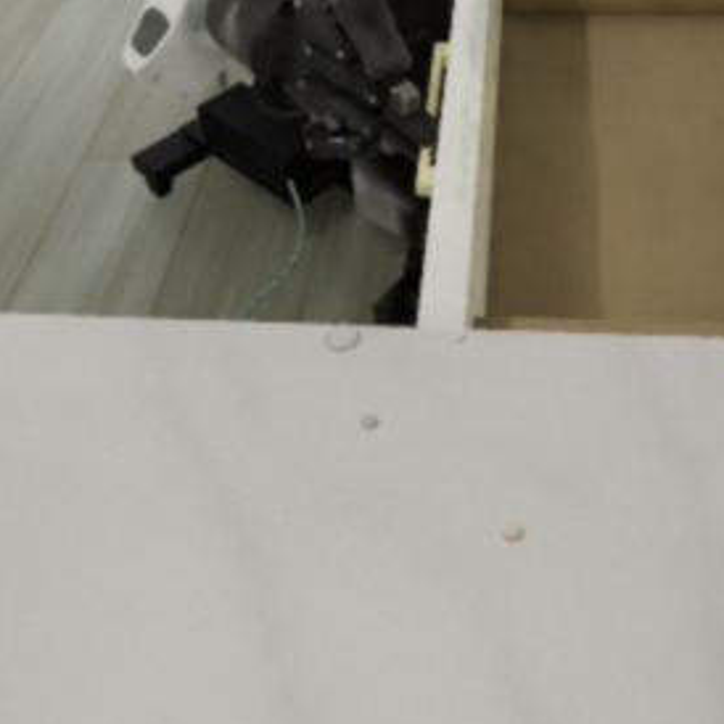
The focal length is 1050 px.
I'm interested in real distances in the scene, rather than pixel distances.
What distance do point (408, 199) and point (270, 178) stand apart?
250 millimetres

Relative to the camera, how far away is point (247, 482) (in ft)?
0.976

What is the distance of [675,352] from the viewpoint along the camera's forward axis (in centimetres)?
31.1

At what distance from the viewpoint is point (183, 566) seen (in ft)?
0.928

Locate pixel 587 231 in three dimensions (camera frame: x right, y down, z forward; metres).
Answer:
(0.143, -0.083, 0.647)

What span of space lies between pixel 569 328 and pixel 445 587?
0.202 m

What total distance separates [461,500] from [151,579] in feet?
0.270

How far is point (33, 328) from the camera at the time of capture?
1.127 ft

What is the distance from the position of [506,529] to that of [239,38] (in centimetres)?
46.2

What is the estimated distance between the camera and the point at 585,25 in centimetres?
80.0

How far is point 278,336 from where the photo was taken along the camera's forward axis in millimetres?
331

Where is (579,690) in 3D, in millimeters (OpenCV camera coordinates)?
(52, 76, 250)

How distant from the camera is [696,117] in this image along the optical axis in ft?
2.335

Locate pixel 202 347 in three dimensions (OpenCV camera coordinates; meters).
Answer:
(-0.049, -0.005, 0.332)

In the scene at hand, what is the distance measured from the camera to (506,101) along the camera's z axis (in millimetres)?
742

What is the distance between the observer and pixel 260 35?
25.21 inches
